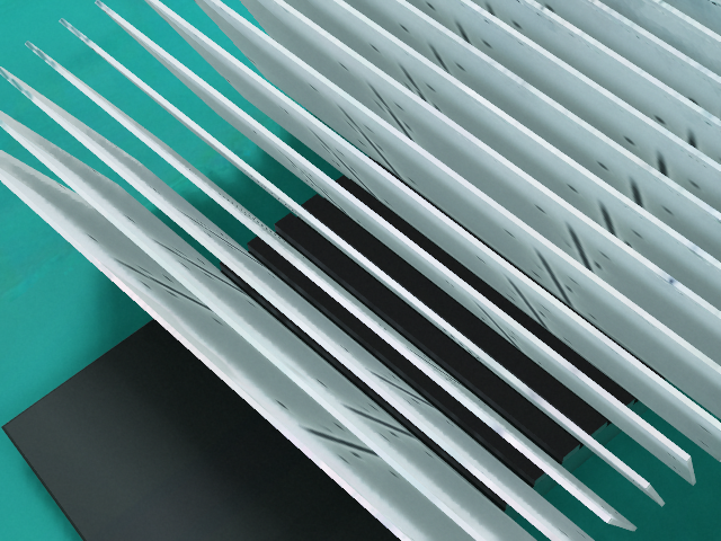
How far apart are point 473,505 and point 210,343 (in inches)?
3.66

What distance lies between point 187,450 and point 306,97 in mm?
138

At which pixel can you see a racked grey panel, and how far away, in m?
(586, 299), 0.426 m

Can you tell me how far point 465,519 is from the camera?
13.59 inches

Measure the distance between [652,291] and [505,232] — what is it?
0.166ft

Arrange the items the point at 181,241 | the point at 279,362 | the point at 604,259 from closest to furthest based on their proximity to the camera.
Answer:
the point at 279,362 < the point at 604,259 < the point at 181,241

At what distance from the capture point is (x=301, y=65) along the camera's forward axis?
0.415 m

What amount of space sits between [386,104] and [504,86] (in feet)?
0.164

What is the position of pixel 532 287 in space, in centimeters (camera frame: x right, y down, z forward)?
(4.8, 0.5, 37.0)

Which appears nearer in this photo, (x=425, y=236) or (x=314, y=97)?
(x=314, y=97)

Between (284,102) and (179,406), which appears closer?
(284,102)

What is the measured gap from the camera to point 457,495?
1.271ft

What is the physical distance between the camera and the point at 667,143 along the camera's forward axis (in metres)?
0.398

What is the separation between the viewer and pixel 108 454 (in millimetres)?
472

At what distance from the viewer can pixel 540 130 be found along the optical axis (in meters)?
0.447

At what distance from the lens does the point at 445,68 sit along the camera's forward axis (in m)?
0.469

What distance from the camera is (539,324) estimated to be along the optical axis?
1.596 ft

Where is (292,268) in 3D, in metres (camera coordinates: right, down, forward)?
(-0.026, -0.001, 0.498)
